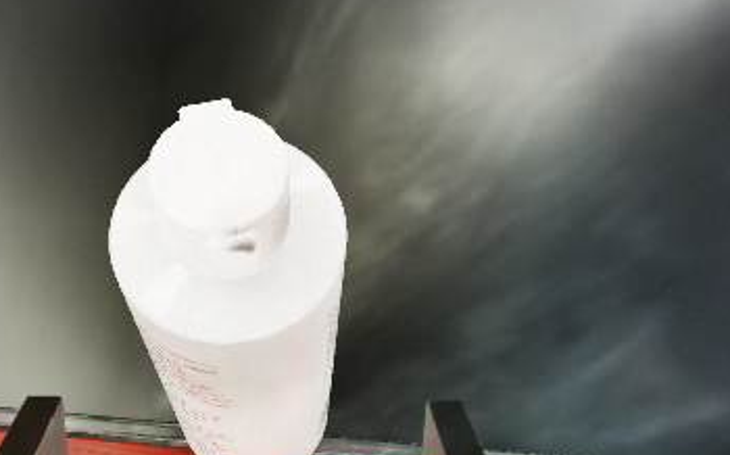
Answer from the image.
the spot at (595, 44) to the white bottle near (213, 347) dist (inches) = 10
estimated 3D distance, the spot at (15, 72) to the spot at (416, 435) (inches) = 8
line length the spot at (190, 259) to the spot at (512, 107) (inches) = 9
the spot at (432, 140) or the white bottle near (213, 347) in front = white bottle near (213, 347)
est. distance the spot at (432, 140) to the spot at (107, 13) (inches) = 6
